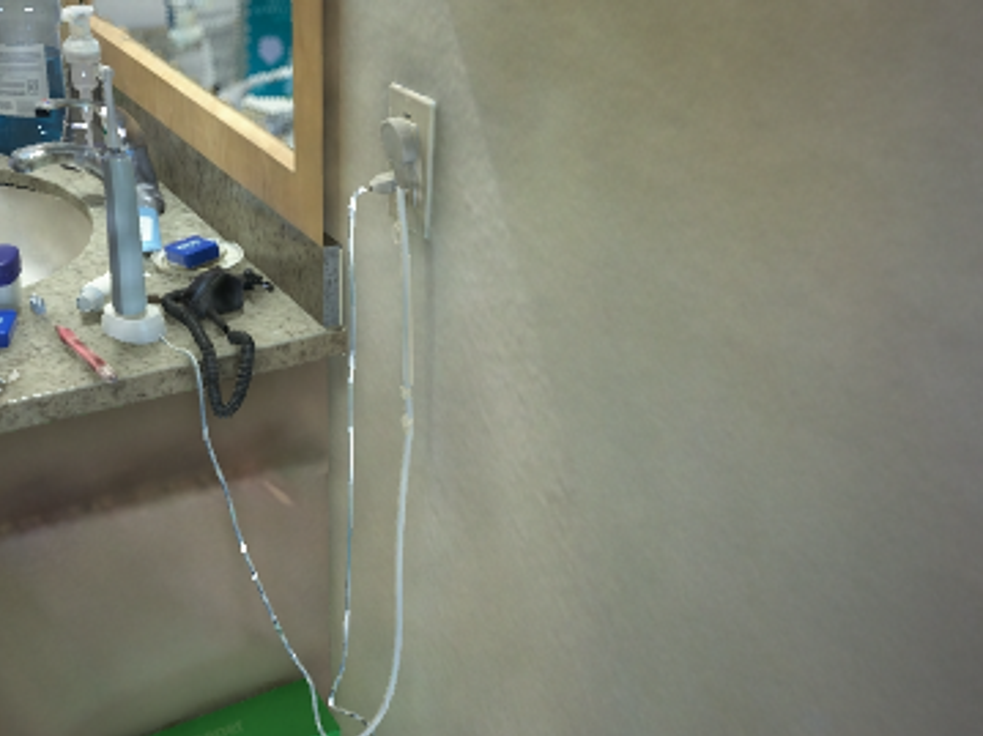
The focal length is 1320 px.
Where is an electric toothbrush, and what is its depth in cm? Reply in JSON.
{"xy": [121, 266], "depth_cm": 119.8}
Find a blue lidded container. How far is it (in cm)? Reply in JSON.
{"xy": [1, 277], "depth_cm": 124.6}
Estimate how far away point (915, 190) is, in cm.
63.6
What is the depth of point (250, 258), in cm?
139.1
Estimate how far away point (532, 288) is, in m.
0.957
